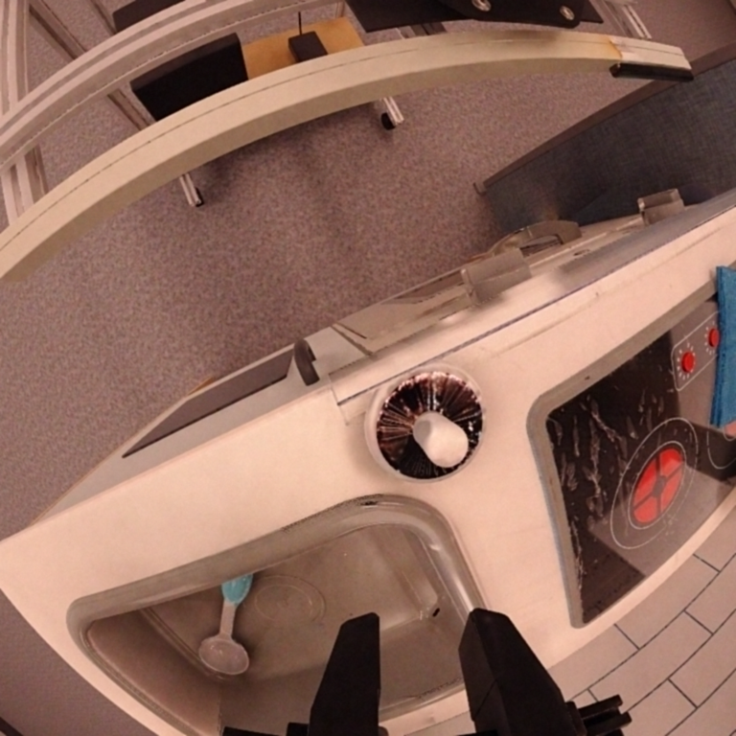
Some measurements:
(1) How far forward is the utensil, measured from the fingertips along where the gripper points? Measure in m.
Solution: About 0.090 m
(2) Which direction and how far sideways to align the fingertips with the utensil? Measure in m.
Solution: Left by 0.133 m
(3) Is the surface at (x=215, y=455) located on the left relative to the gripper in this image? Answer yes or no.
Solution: Yes
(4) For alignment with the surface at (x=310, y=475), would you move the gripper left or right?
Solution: Left
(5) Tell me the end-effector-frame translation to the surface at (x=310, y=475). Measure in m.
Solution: Left by 0.039 m, then up by 0.025 m, then forward by 0.058 m
